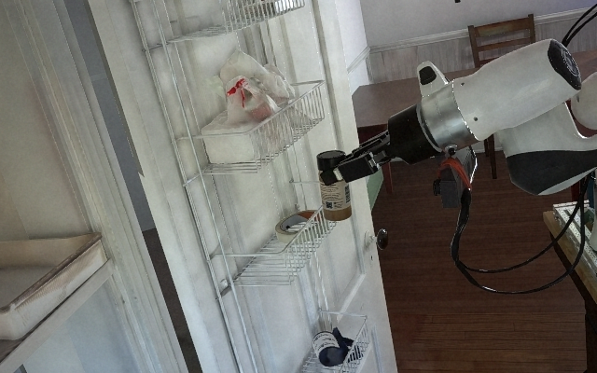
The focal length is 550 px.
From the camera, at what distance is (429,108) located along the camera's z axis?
0.713 m

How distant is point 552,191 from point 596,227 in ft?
1.738

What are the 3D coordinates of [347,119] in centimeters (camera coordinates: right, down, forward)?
(12.3, -16.8, 139.7)

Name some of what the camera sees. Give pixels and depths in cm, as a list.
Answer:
- white tray (68, 274): 65.6 cm
- spice bottle (338, 212): 84.0 cm

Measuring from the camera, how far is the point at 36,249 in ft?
2.418

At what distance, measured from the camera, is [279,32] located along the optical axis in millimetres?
1102

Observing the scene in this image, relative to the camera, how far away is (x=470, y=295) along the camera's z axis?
8.371 feet

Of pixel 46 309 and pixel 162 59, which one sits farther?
pixel 162 59

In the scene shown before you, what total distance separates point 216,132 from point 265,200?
23.9cm

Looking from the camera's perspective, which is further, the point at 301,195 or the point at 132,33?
the point at 301,195

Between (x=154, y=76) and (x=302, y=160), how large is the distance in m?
0.471

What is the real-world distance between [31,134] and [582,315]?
7.375 ft

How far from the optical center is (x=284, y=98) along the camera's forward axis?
3.064ft

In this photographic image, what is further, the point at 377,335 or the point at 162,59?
the point at 377,335

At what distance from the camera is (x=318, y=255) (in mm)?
1226

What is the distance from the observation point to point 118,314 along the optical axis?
2.498 ft

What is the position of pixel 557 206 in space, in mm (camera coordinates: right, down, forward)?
(660, 51, 1414)

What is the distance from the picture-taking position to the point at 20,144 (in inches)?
27.10
